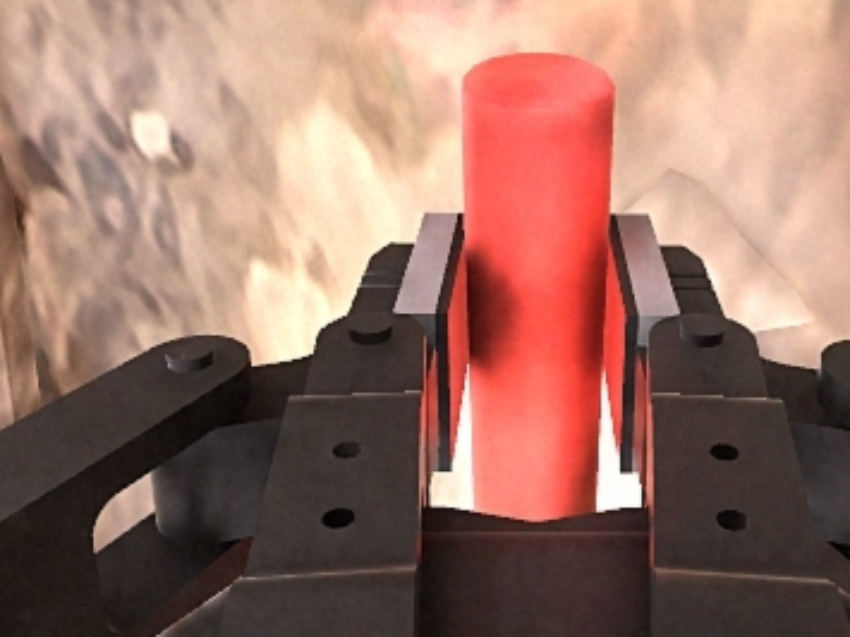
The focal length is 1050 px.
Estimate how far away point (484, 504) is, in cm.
16.5
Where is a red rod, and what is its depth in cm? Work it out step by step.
Location: (547, 456)
Edges: (466, 287), (605, 287)
Apparent size = 605 − 466 = 139 px
True size ≈ 1.9 cm
Depth = focal length × true size ÷ apparent size = 1050 × 1.9 ÷ 139 = 14.4 cm
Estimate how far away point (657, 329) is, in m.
0.120
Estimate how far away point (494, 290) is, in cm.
14.4
